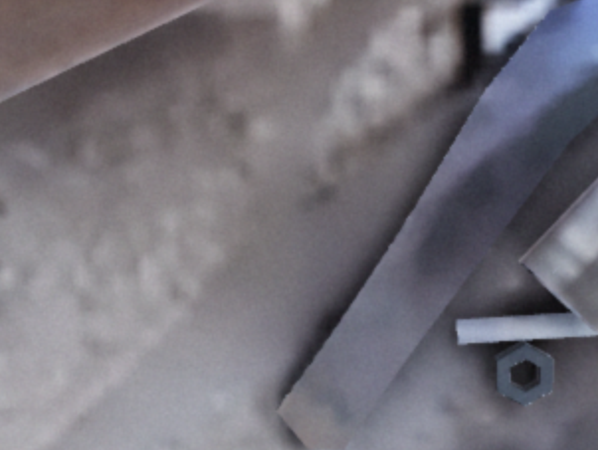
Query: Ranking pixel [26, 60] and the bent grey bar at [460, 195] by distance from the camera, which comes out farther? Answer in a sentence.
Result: Given pixel [26, 60] and the bent grey bar at [460, 195], the farther one from the lens is the bent grey bar at [460, 195].
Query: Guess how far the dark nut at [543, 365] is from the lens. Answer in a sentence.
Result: The distance from the camera to the dark nut at [543, 365] is 26.7 centimetres.
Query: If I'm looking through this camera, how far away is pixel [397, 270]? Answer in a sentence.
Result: Looking through the camera, pixel [397, 270] is about 27.1 centimetres away.
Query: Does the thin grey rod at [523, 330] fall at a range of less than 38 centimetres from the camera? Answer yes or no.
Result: Yes
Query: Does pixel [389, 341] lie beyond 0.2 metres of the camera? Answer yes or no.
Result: Yes
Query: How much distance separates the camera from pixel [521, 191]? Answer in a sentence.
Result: From the lens, pixel [521, 191] is about 26.7 centimetres away.
